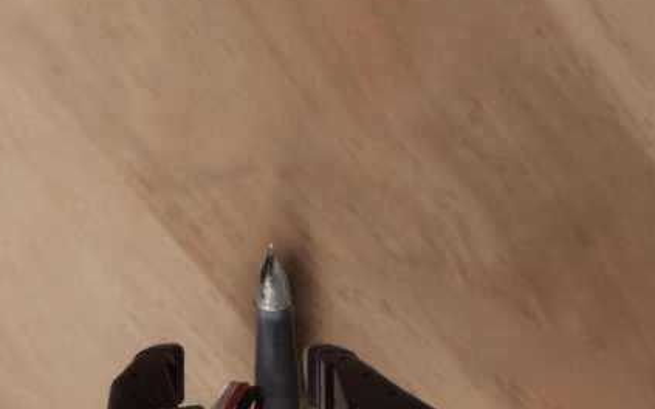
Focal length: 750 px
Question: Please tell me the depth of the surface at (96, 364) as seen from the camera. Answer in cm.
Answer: It's 21.7 cm away.

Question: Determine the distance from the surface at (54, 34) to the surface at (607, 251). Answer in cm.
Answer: Close to 16.1 cm.

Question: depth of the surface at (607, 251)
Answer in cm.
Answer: Around 22.0 cm.

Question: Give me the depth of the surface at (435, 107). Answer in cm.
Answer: Approximately 20.3 cm.

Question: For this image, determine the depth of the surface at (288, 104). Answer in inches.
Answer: Roughly 7.8 in.

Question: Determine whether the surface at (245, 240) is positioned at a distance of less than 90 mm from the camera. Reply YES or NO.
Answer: NO.

